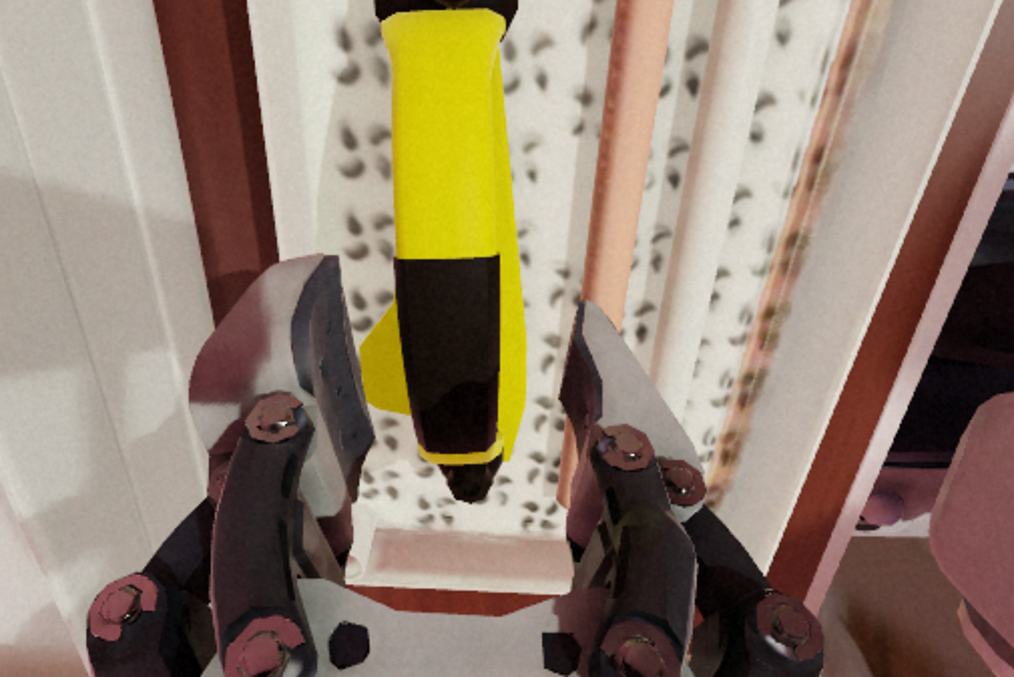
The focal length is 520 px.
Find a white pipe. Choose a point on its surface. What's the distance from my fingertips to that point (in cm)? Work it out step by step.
Where the fingertips would meet: pixel (466, 303), depth ≈ 12.8 cm
White pipe: pixel (719, 159), depth ≈ 15.2 cm
Ahead = object depth - fingertip depth = 15.2 - 12.8 = 2.4 cm
Right of the fingertips ≈ 7.5 cm
Down from the fingertips ≈ -4.6 cm
Distance = √(ahead² + right² + down²) = √(2.4² + 7.5² + (-4.6)²) = 9.1 cm
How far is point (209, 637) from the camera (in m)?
0.08
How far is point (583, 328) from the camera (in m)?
0.11
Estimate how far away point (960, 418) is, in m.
0.60
